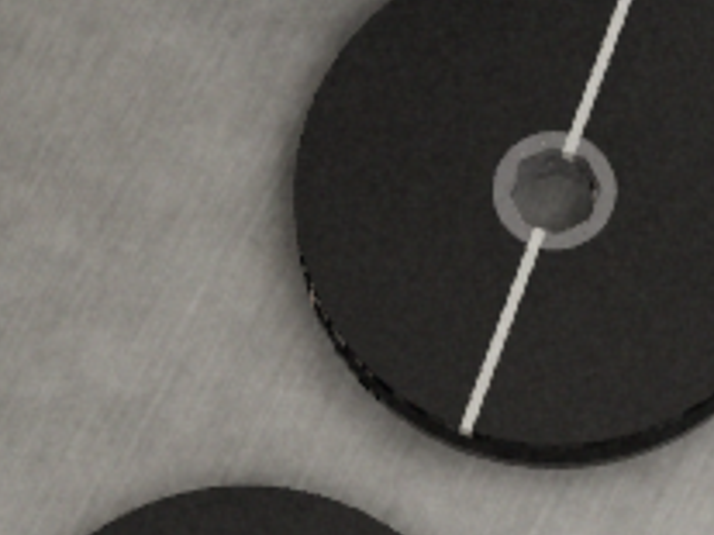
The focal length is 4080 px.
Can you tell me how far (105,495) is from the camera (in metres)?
1.091

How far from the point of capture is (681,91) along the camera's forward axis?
3.613 feet

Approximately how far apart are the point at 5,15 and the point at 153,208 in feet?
0.230

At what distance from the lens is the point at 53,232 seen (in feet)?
3.646

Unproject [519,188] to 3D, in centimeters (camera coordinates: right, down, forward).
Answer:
(4.4, -2.1, 110.3)

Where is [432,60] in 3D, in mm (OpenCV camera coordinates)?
(21, -56, 1106)

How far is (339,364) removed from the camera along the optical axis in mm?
1099

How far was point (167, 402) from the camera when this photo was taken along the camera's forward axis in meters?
1.097

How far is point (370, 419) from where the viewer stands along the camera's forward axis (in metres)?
1.094

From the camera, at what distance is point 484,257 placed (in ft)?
3.578

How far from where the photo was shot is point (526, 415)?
1.079m

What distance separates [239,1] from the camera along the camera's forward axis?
3.699ft

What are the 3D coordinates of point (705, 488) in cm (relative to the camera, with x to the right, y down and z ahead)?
(9.3, 5.9, 108.6)
